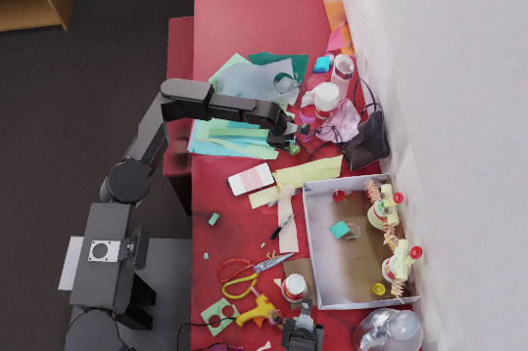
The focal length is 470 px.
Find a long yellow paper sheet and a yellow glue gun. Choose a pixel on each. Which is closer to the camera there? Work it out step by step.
Long yellow paper sheet: pixel (302, 173), depth ≈ 149.7 cm
Yellow glue gun: pixel (273, 314), depth ≈ 130.7 cm
Depths: 130.7 < 149.7
Closer to the camera: yellow glue gun
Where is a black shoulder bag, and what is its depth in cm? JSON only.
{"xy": [371, 144], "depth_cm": 142.9}
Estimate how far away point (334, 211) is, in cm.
145.3
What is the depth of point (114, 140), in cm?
260.3
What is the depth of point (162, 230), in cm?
229.2
